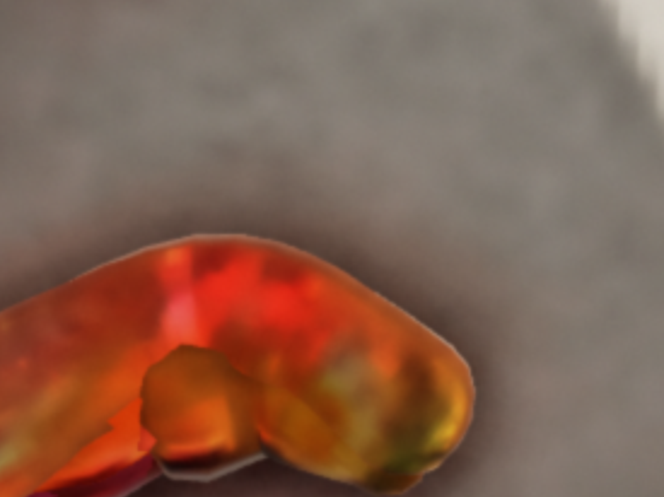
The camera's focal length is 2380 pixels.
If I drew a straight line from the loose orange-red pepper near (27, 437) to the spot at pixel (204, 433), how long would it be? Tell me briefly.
2.3 centimeters

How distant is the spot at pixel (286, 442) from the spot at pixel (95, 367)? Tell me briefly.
Roughly 2.7 centimeters.

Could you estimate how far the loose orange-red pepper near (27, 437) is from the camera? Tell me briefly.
31.6 centimeters, roughly.

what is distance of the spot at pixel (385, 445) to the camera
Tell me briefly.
Around 31.5 centimeters.

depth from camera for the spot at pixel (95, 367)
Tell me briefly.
Roughly 31.7 centimeters.

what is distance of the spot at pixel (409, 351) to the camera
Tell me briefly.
31.6 centimeters.

